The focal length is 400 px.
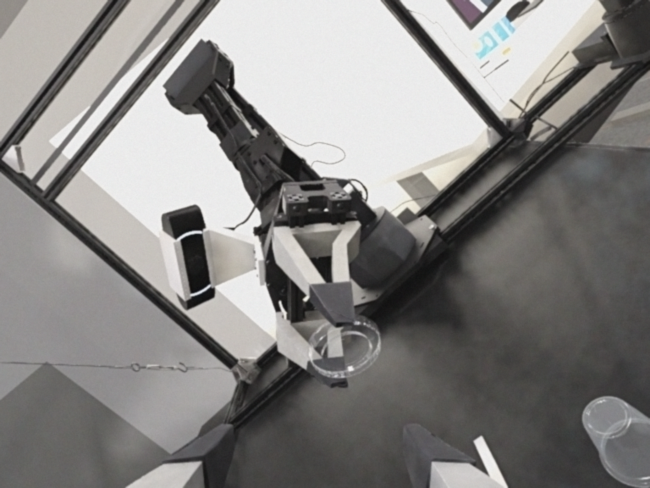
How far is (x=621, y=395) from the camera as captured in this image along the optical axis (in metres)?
0.274

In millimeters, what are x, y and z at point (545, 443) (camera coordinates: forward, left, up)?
(289, -159, -144)

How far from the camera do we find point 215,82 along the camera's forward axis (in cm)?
52.8

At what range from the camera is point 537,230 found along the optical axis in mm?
489

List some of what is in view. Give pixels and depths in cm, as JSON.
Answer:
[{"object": "cup lid", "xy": [355, 354], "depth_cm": 24.8}]

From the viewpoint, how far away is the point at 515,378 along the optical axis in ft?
1.153

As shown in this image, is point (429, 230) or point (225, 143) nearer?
point (225, 143)

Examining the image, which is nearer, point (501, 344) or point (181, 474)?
point (181, 474)

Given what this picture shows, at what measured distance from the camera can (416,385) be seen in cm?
44.5

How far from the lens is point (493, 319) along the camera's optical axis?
0.429 metres

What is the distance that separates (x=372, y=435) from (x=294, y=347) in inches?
8.49

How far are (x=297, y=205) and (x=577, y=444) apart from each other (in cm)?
24.8

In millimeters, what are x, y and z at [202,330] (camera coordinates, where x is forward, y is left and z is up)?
(873, 266, -189)

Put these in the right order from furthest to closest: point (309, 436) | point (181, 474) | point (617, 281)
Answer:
point (309, 436)
point (617, 281)
point (181, 474)

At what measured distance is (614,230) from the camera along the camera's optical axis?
0.392m

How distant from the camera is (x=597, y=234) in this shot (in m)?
0.405

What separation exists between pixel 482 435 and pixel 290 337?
0.606ft

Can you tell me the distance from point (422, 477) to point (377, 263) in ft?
1.696
